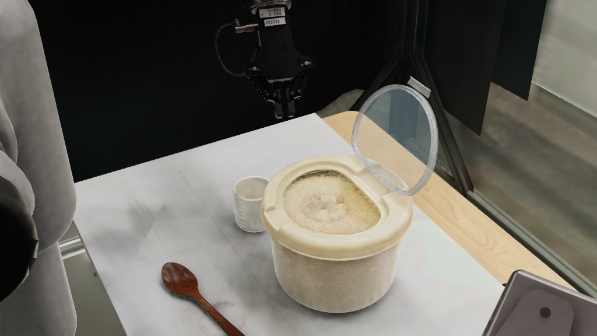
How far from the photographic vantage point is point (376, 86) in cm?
228.2

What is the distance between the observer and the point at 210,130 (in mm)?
2420

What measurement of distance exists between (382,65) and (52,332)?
7.034ft

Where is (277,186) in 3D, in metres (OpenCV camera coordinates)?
(-0.029, 0.025, 0.982)

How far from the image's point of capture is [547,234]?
2098 mm

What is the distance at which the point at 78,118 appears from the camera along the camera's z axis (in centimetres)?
217.1

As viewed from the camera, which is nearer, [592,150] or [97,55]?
[97,55]

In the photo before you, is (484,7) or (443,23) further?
(443,23)

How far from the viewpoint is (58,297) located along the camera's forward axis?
64.1cm

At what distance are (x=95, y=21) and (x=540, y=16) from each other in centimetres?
141.6

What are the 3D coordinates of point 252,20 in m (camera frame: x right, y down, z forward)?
(-0.144, -0.457, 2.258)

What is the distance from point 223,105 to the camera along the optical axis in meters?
2.384

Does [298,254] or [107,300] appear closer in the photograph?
[298,254]

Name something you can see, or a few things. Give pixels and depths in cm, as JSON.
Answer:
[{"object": "brown wooden spoon", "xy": [180, 275], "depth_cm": 104.9}, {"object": "clear container lid", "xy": [383, 163], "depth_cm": 97.8}]

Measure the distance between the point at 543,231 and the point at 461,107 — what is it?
450 millimetres

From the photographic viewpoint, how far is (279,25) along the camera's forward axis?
973 mm

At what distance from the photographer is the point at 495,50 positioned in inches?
80.22

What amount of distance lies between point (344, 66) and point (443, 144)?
0.570 meters
